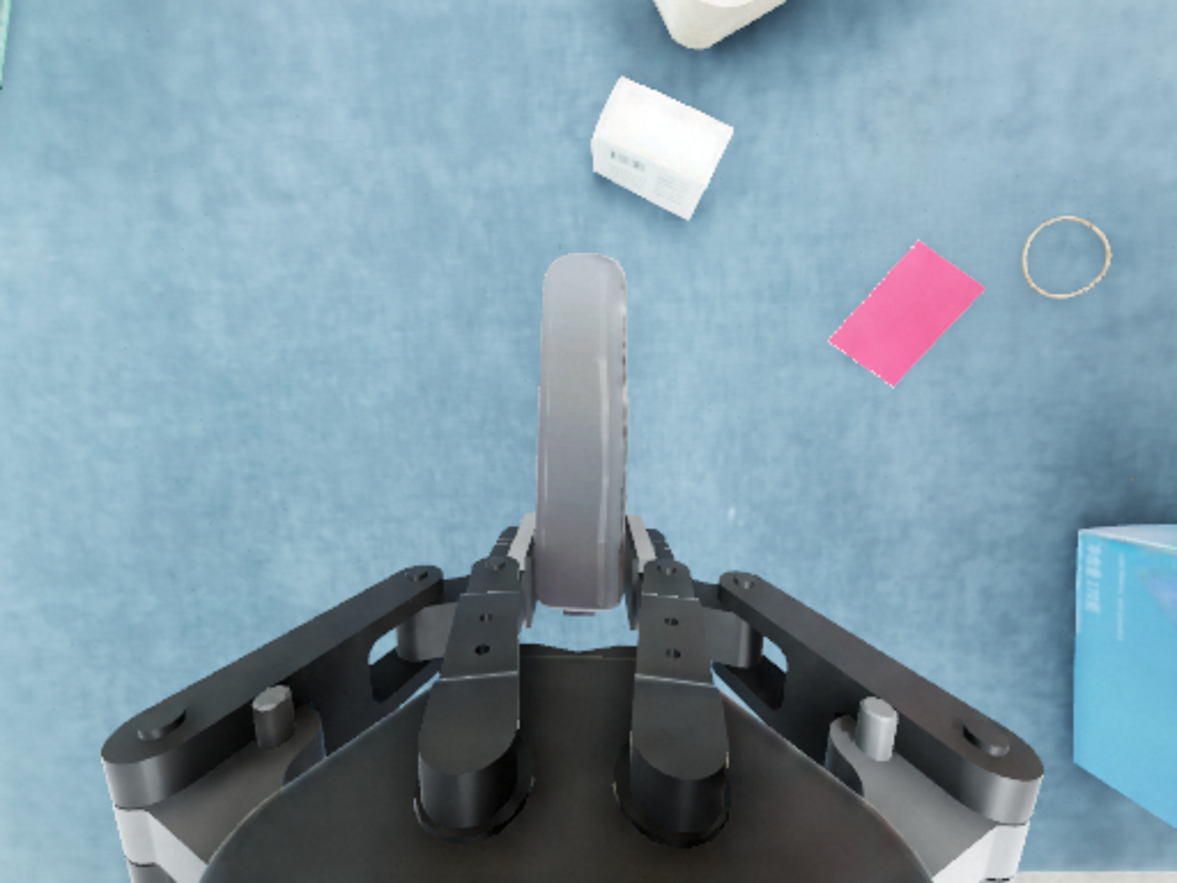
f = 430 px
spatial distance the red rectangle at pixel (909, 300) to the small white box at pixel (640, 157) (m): 0.165
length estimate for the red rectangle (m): 0.071
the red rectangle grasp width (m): 0.044
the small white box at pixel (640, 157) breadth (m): 0.057
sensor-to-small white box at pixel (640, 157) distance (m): 0.199
